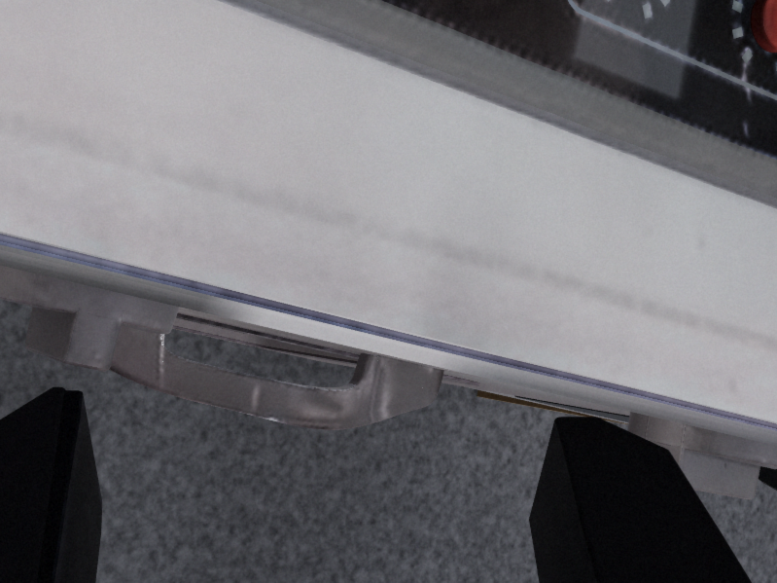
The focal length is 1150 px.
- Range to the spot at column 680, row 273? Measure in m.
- 0.226 meters from the camera.
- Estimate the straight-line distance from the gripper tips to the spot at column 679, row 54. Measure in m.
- It measures 0.127 meters.
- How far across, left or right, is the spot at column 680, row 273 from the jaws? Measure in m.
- 0.074 meters to the right, more or less.
